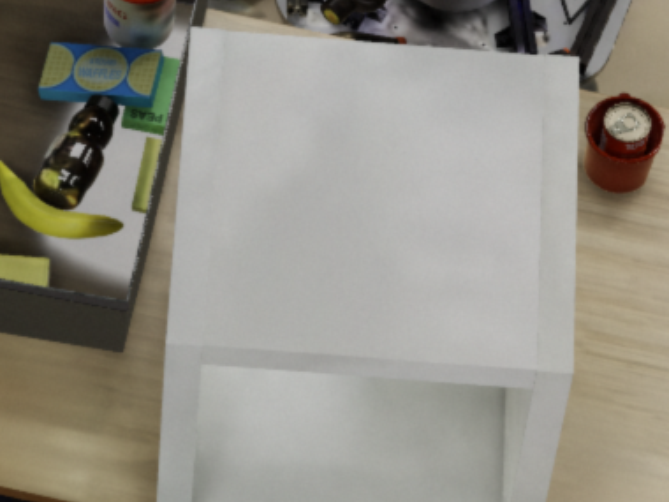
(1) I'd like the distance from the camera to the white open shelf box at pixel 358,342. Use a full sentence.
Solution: The white open shelf box at pixel 358,342 is at a depth of 4.28 meters.
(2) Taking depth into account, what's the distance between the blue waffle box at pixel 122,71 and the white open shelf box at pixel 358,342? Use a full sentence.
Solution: distance from the blue waffle box at pixel 122,71 to the white open shelf box at pixel 358,342 is roughly 0.73 meters
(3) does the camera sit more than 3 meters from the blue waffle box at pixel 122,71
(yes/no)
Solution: Yes.
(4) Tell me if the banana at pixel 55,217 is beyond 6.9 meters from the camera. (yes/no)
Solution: No.
